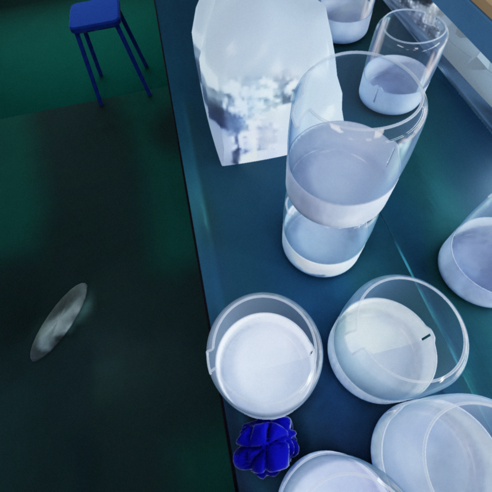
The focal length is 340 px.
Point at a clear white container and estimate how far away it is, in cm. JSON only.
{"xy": [279, 369], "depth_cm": 63.7}
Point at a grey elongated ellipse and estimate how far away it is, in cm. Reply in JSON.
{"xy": [70, 304], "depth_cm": 152.5}
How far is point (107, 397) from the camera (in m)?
1.333
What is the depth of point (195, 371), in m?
1.360
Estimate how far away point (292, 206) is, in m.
0.735
